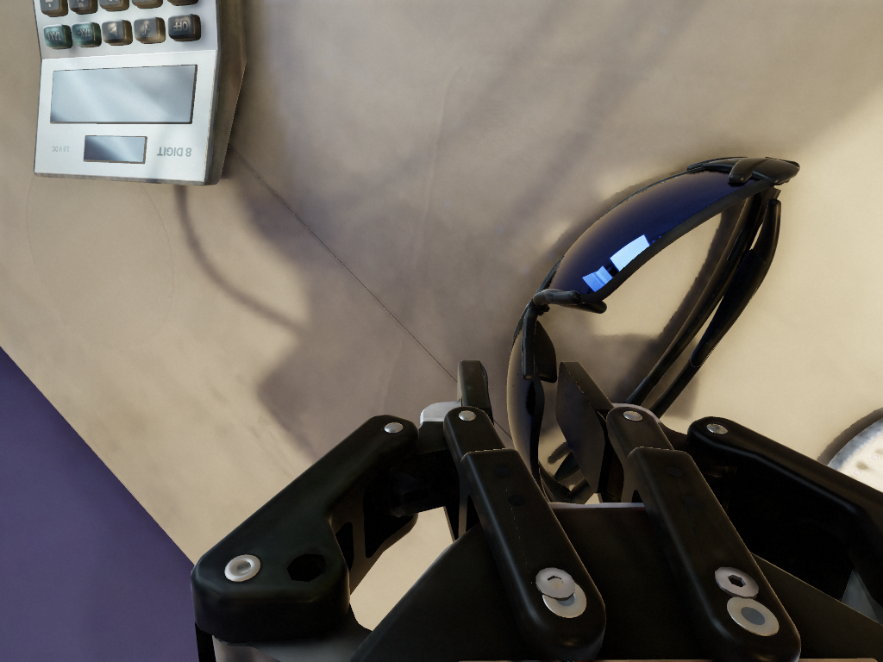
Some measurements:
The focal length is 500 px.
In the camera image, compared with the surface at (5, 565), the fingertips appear higher.
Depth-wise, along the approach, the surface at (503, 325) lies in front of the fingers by 2.9 cm.
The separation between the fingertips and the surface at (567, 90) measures 9.9 cm.
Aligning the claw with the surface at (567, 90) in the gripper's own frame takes 1.6 cm to the right and 9.5 cm up.
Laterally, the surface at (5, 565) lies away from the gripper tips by 25.5 cm to the left.
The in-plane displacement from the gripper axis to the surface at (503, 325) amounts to 0.1 cm to the left and 1.2 cm up.
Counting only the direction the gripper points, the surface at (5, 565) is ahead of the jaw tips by 6.3 cm.
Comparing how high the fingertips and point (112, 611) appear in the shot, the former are higher.
